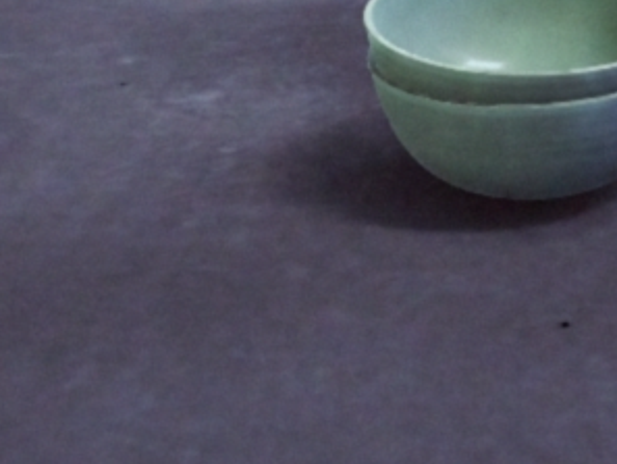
Input: Does the spot at (408, 63) or the spot at (113, 194) sit farther from the camera?
Output: The spot at (113, 194).
Input: Compute the depth of the spot at (115, 392) in camera coordinates.
Output: 15.9in.
Input: Camera distance of the green bowl seen at (526, 136)?
Output: 17.5in.
Input: Between the spot at (269, 261) and the spot at (5, 36), which is at greater depth?
Output: The spot at (5, 36).
Input: how far away is the spot at (75, 294) from the camera in this shot
Output: 18.3in.
Input: Report the depth value at the spot at (534, 259).
Output: 17.8in.
